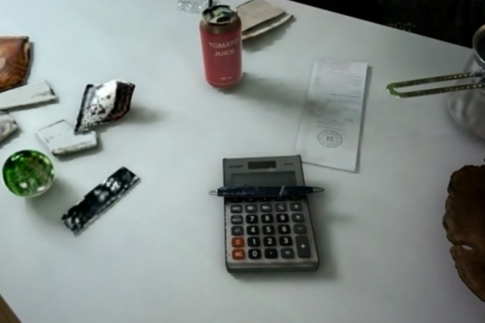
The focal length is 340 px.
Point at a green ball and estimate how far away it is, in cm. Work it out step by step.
Location: (29, 164)
Endpoints: (28, 149), (28, 197)
Size in the image = 197 - 149 = 48 px
True size ≈ 6.3 cm
Distance from the camera = focal length * true size / size in the image = 340 * 6.3 / 48 = 44.6 cm
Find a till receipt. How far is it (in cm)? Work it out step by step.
Location: (339, 142)
Endpoints: (304, 110), (361, 116)
Size in the image = sqrt((361 - 304)^2 + (116 - 110)^2) = 57 px
True size ≈ 8.4 cm
Distance from the camera = focal length * true size / size in the image = 340 * 8.4 / 57 = 50.1 cm
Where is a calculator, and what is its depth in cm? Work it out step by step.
Location: (290, 236)
Endpoints: (224, 235), (314, 232)
Size in the image = sqrt((314 - 224)^2 + (235 - 232)^2) = 90 px
True size ≈ 10.1 cm
Distance from the camera = focal length * true size / size in the image = 340 * 10.1 / 90 = 38.2 cm
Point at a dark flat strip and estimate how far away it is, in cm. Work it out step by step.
Location: (92, 199)
Endpoints: (66, 226), (131, 172)
Size in the image = sqrt((131 - 66)^2 + (226 - 172)^2) = 85 px
True size ≈ 10.9 cm
Distance from the camera = focal length * true size / size in the image = 340 * 10.9 / 85 = 43.6 cm
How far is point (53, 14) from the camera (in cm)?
82.7
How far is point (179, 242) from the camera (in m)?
0.41
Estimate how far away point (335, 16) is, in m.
0.70
